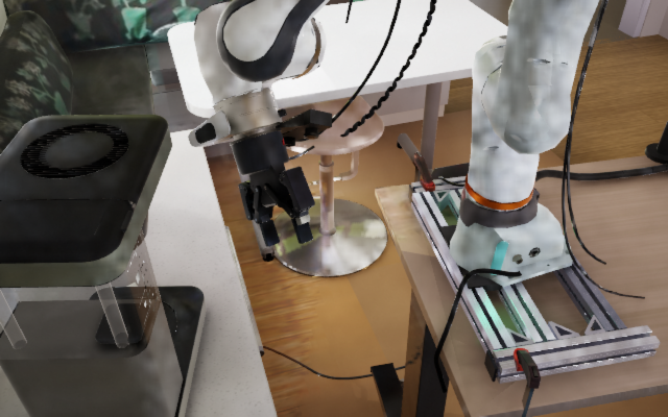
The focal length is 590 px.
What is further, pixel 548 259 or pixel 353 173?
pixel 353 173

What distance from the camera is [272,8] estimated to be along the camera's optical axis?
67.9cm

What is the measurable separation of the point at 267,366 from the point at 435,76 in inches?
43.47

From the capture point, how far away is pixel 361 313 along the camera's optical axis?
2.12 m

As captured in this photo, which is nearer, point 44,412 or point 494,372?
point 44,412

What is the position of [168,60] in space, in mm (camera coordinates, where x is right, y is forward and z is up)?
(-717, 2576, 641)

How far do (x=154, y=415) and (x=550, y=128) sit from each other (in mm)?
626

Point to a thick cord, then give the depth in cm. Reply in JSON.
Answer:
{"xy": [603, 175], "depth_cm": 135.5}

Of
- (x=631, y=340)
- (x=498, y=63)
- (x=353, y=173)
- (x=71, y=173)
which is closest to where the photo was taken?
(x=71, y=173)

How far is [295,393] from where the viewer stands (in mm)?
1860

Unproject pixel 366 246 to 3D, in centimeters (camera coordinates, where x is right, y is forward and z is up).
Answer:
(13.2, 237.5, -15.2)

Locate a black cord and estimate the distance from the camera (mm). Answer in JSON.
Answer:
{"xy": [448, 326], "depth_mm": 988}

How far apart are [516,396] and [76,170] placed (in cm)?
71.3

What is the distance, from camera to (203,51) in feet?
2.65

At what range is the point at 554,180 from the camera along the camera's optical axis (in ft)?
4.50

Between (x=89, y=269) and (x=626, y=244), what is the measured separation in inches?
41.17

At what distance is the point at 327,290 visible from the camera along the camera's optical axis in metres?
2.21

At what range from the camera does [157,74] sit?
2509 mm

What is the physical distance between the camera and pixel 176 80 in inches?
100.50
